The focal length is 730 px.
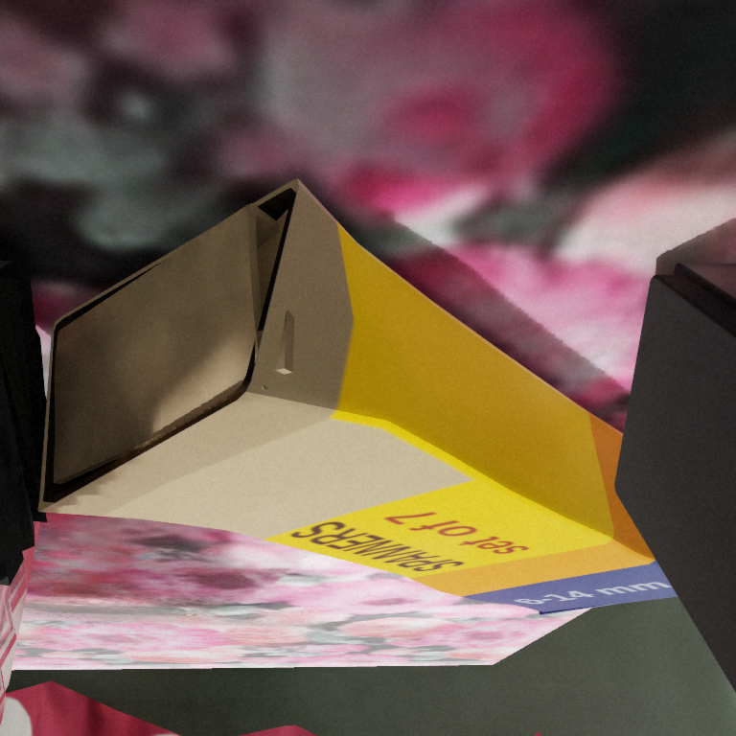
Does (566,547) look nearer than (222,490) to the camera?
No

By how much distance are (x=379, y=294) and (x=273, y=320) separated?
0.015 m

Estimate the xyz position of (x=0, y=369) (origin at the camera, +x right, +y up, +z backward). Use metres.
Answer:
(-0.034, 0.000, -0.069)

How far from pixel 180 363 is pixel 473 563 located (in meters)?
0.062

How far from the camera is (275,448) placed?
2.70 inches

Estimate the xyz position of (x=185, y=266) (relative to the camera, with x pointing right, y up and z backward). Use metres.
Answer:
(-0.017, 0.009, -0.069)

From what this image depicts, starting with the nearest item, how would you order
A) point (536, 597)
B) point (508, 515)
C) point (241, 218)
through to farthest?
point (241, 218), point (508, 515), point (536, 597)

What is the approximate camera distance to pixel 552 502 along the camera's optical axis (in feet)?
0.286

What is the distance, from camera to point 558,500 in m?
0.088

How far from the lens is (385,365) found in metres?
0.069

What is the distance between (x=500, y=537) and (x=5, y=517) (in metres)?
0.058

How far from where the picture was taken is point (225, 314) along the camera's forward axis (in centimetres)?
6.3

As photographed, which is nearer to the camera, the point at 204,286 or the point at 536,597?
the point at 204,286

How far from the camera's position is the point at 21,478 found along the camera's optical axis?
0.074m

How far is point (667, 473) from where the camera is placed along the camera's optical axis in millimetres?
73

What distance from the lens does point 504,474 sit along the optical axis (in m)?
0.081

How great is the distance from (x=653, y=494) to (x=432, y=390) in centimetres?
2.6
